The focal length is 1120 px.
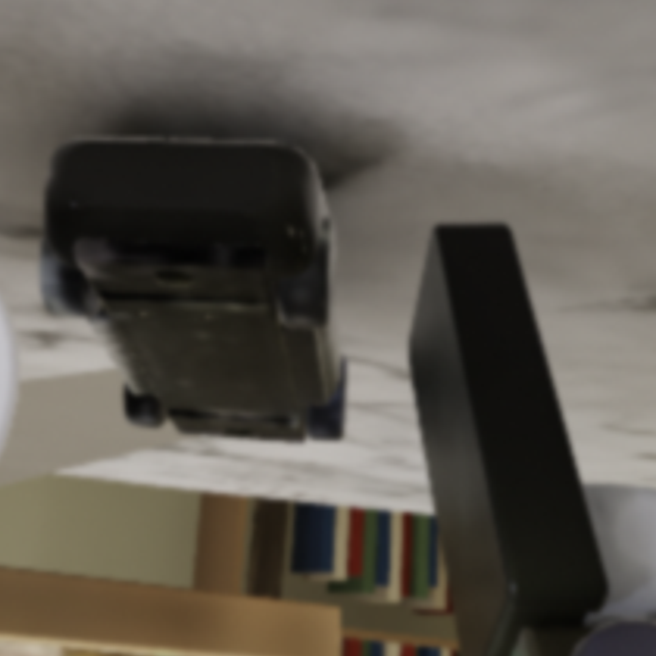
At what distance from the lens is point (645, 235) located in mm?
134

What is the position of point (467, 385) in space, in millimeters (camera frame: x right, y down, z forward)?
(11, 4, 95)

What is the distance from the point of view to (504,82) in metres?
0.098

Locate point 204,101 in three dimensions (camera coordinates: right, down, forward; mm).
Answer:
(-12, -22, 105)

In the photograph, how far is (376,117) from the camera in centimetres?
10.6

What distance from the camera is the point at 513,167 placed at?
0.116m

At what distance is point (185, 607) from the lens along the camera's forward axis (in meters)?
0.487

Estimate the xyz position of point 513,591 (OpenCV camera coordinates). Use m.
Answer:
(0.013, 0.018, 0.085)

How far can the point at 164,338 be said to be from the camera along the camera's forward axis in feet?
0.402

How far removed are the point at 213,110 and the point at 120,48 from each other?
0.046 ft

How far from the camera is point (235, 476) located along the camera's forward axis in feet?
1.233

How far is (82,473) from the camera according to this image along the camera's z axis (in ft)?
1.321

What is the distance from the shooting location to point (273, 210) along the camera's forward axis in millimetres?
99

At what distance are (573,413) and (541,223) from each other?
111mm
